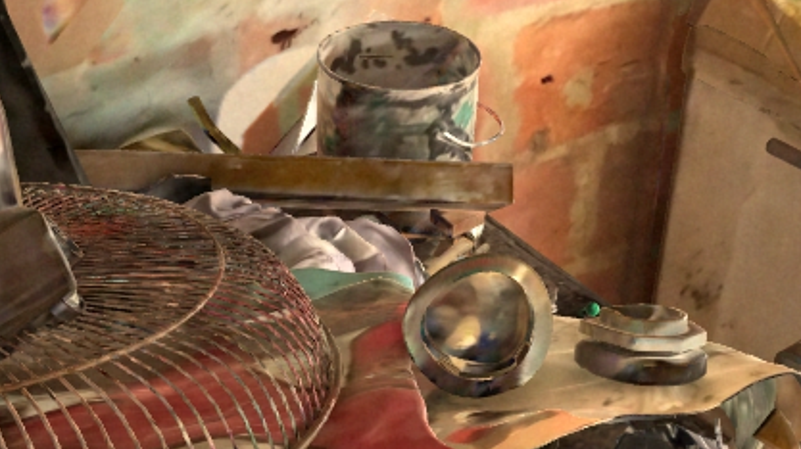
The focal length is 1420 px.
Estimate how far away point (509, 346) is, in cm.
81.1
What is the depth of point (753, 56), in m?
1.692
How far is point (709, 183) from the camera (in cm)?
181.2
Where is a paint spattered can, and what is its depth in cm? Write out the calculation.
Location: (388, 118)
Edges: (317, 88), (478, 92)
Apparent size = sqrt((478 - 317)**2 + (92 - 88)**2) = 161 px
True size ~ 15.4 cm
Distance from the camera = focal length * true size / apparent size = 1420 * 15.4 / 161 = 135.8 cm
